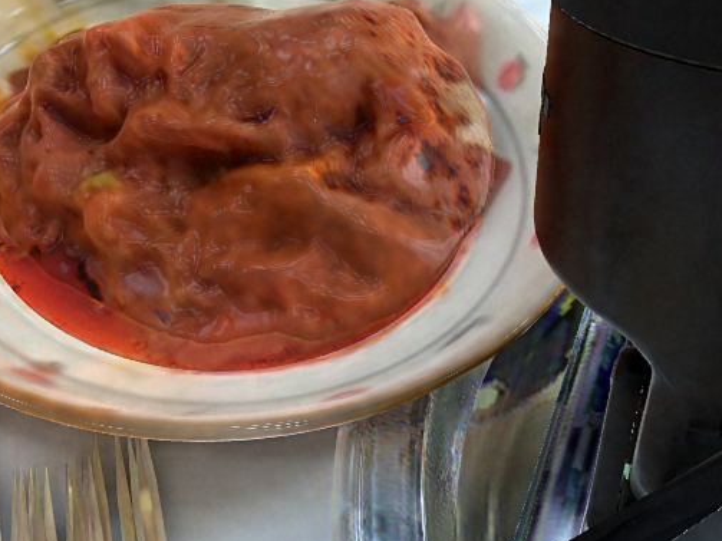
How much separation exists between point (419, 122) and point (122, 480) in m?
0.141

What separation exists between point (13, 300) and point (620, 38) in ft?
0.611

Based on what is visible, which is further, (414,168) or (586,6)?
(414,168)

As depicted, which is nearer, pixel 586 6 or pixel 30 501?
pixel 586 6

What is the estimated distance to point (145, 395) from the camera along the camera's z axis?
0.199 metres

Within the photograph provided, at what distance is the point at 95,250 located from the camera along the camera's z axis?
0.231 metres

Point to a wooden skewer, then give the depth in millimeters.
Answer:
(145, 504), 198 millimeters

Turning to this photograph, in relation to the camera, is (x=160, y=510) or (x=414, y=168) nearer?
(x=160, y=510)

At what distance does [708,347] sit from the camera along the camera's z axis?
0.366 ft

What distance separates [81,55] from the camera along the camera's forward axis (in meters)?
0.247

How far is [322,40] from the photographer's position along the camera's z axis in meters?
0.244

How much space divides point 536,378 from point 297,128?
12.9 cm

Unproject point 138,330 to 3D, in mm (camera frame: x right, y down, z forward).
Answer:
(-64, 17, 221)

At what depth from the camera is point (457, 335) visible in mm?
215

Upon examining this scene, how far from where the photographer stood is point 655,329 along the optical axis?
4.55 inches

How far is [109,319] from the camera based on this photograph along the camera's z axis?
0.223 meters

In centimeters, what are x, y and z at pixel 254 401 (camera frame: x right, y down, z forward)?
(-2.8, 3.4, 20.1)
